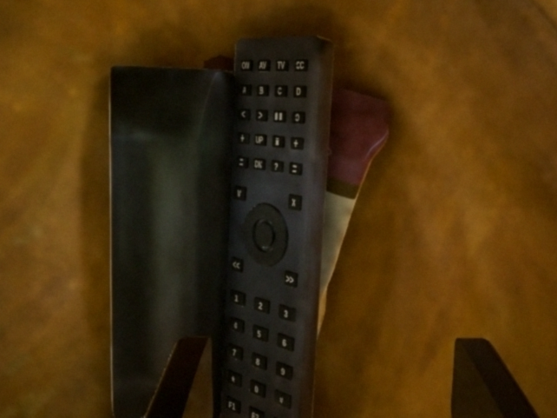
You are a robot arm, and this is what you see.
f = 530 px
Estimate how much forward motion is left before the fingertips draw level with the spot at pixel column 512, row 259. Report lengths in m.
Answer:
About 0.080 m
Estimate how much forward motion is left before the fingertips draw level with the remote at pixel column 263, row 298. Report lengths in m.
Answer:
About 0.092 m
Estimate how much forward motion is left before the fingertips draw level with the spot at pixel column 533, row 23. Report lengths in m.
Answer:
About 0.026 m
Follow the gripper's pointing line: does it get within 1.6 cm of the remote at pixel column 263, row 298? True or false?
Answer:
False
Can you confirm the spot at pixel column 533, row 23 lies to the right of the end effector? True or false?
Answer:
True
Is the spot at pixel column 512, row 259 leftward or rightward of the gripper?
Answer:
Right
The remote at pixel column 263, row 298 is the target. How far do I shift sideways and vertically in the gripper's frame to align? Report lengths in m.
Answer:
Left by 0.024 m, down by 0.028 m
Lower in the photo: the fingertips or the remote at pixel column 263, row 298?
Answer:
The fingertips
